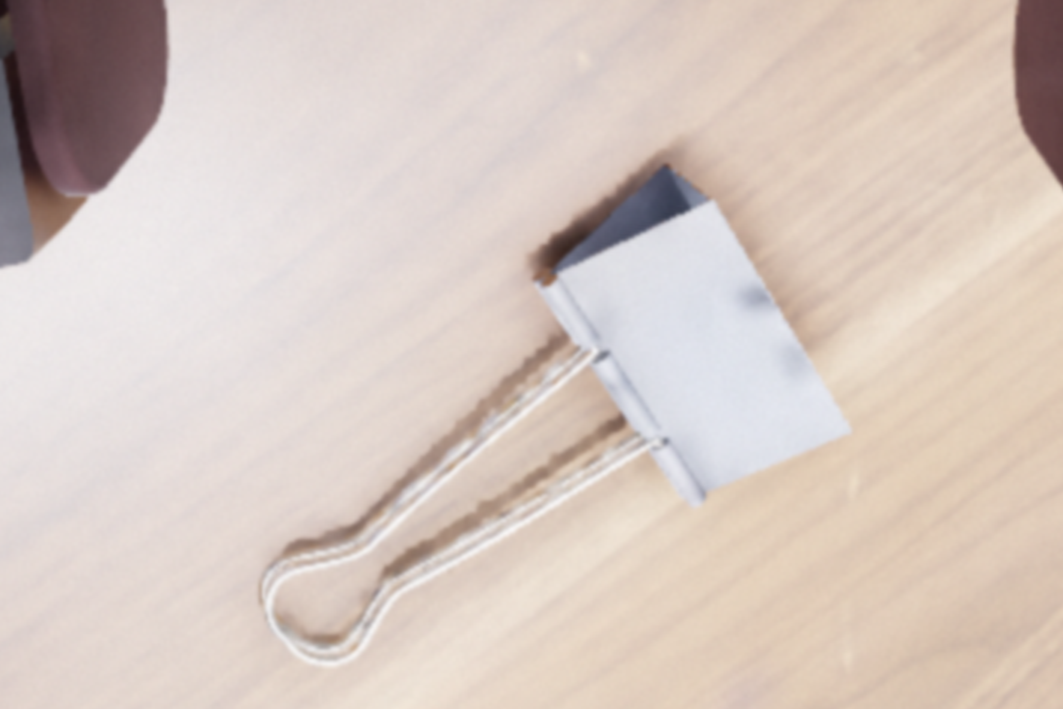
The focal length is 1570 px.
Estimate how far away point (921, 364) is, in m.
0.304
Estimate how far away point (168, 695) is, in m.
0.261
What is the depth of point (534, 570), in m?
0.282
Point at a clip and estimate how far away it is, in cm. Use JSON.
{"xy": [674, 284], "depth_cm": 25.7}
